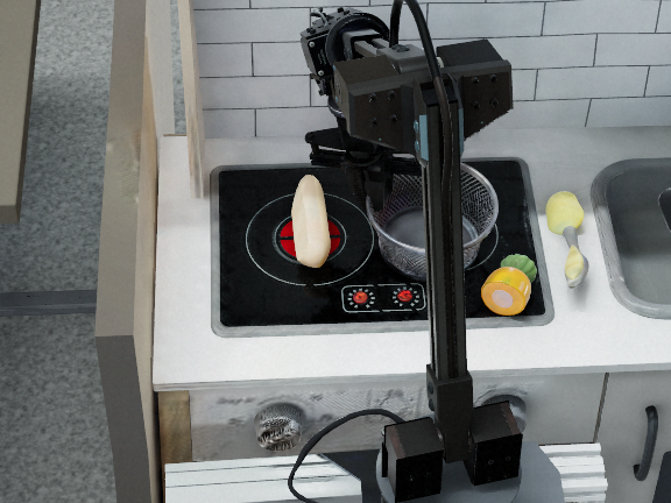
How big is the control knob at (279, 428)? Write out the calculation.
Actual size ≈ 3.7 cm
Edge pixels: (255, 428), (301, 428)
Size in the image = 301 − 255 = 46 px
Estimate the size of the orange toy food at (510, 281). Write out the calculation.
Actual size ≈ 5.3 cm
Edge pixels: (495, 313), (524, 255)
Size in the image = √((524 − 495)² + (313 − 255)²) = 65 px
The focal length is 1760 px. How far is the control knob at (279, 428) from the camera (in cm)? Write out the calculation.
Distance from the camera = focal length × actual size ÷ size in the image = 1760 × 3.7 ÷ 46 = 141.6 cm
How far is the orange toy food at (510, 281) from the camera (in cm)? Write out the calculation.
Distance from the camera = focal length × actual size ÷ size in the image = 1760 × 5.3 ÷ 65 = 143.5 cm
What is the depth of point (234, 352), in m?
1.401
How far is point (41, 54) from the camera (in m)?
2.652
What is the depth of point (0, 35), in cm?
164.6
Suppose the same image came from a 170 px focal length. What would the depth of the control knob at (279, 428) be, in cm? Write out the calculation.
Distance from the camera = focal length × actual size ÷ size in the image = 170 × 3.7 ÷ 46 = 13.7 cm
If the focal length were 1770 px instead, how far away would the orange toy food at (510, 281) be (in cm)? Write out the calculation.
Distance from the camera = focal length × actual size ÷ size in the image = 1770 × 5.3 ÷ 65 = 144.3 cm
